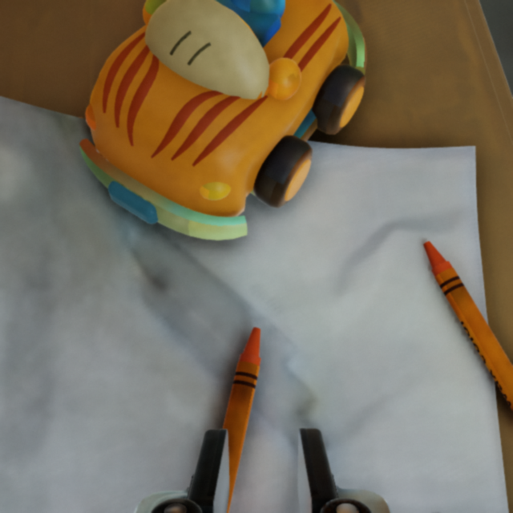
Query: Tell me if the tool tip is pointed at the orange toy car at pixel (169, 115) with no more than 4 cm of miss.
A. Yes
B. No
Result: B
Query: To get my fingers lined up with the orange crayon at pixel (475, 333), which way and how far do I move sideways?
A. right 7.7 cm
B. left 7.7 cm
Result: A
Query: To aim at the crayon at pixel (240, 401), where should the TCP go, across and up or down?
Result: left 0.7 cm, then up 0.5 cm
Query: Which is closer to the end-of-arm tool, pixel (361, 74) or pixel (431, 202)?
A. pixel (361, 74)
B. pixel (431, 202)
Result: B
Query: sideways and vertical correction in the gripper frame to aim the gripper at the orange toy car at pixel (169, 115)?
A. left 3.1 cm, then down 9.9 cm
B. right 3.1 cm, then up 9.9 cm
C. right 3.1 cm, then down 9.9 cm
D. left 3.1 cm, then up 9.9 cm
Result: D
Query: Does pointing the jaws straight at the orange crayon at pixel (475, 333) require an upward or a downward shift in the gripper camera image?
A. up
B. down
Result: A
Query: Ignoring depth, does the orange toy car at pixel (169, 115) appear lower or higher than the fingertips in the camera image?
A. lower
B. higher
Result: B
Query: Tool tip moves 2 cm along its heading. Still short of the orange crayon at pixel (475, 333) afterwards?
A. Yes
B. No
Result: A
